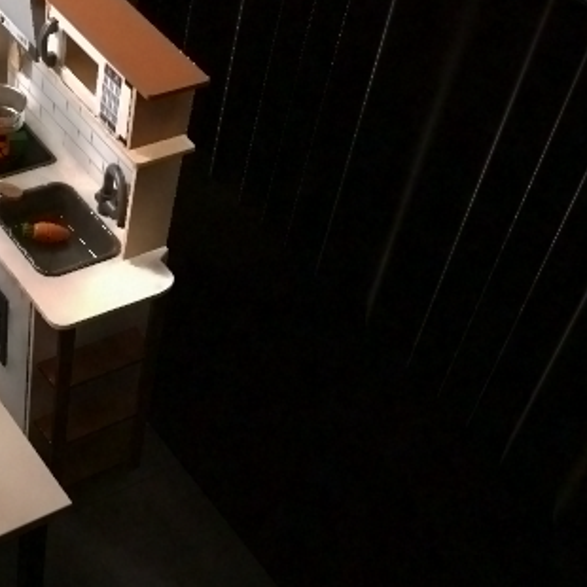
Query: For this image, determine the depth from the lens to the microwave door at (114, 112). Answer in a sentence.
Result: The depth is 1.96 m.
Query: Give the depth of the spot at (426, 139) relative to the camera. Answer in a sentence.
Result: It's about 2.62 m away.
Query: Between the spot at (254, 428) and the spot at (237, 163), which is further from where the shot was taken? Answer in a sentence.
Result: The more distant is the spot at (237, 163).
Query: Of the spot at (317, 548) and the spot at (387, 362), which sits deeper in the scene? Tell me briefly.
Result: The spot at (387, 362), I'd say.
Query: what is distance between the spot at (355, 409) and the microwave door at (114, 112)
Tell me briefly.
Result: Approximately 1.08 m.
